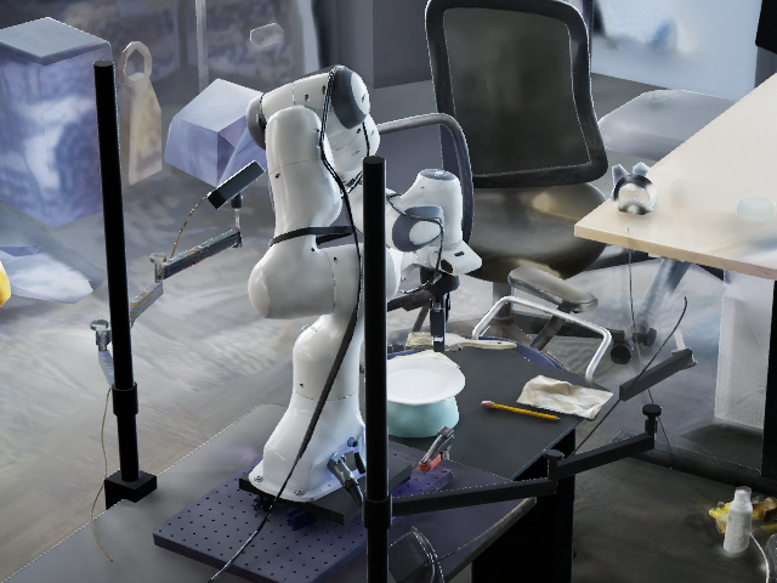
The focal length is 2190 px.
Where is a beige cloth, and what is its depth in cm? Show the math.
Location: (578, 402)
Endpoints: (523, 387), (602, 405)
Apparent size = sqrt((602 - 523)^2 + (405 - 387)^2) = 81 px
Real size: about 16.4 cm
Distance from the camera = focal length * real size / apparent size = 2190 * 16.4 / 81 = 443.4 cm
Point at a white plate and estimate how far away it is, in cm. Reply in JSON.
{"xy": [413, 380], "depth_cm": 422.3}
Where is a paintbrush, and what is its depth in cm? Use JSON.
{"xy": [455, 343], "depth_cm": 421.9}
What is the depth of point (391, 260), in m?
3.62
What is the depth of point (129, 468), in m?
3.75
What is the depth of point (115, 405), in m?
3.70
